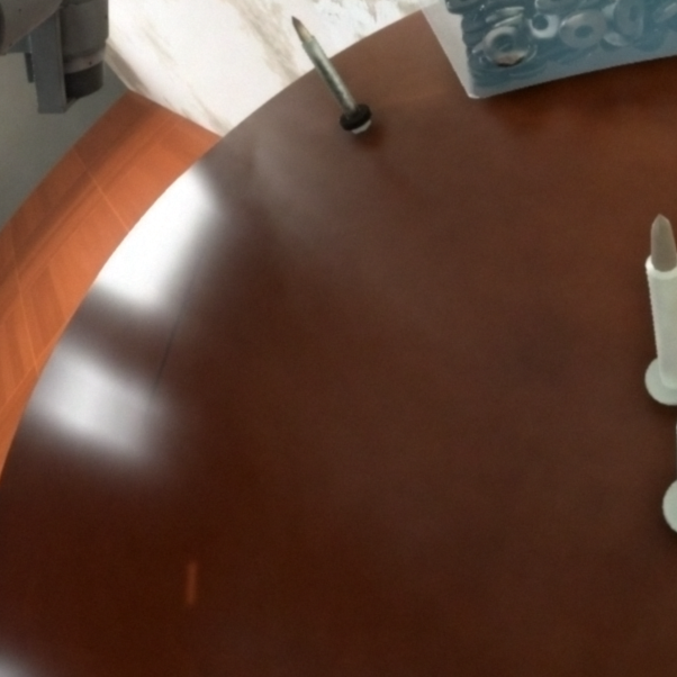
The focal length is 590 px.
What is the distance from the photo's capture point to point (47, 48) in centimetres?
42.9

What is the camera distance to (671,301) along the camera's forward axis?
0.284 feet

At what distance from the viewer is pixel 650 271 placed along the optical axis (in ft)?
0.28

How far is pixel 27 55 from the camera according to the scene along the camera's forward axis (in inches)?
18.62

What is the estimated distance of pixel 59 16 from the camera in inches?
16.27

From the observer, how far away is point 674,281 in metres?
0.08

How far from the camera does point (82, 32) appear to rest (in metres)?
0.44
